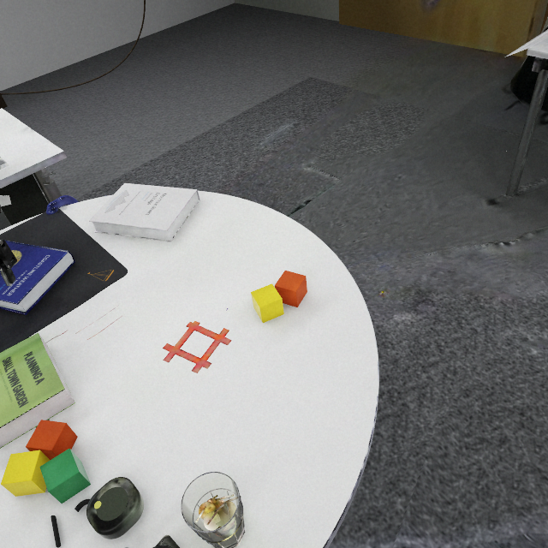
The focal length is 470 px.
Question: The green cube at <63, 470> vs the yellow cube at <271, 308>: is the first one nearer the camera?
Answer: yep

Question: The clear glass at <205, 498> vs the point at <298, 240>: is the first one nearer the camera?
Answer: yep

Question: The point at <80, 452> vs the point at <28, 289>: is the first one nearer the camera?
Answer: yep

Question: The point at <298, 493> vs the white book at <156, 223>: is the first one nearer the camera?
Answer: yep

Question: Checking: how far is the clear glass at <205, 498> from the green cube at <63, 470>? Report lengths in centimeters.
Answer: 24.3 centimetres

